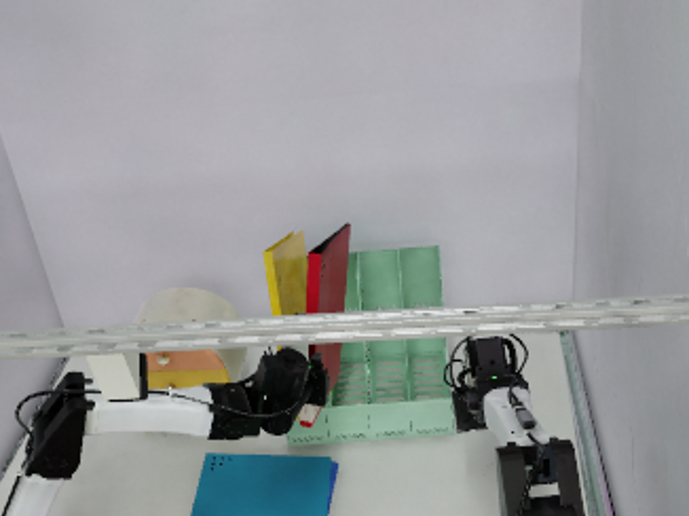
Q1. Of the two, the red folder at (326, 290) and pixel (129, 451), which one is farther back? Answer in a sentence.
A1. Between the red folder at (326, 290) and pixel (129, 451), the greater distance from the camera belongs to pixel (129, 451).

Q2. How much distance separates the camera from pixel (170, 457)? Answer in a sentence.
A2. Relative to the camera, pixel (170, 457) sits at a depth of 1.81 m.

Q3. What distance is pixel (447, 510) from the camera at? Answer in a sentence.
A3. By my estimate, pixel (447, 510) is 1.61 m from the camera.

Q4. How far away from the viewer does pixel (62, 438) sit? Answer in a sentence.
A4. Measured from the camera, pixel (62, 438) is 1.27 m away.

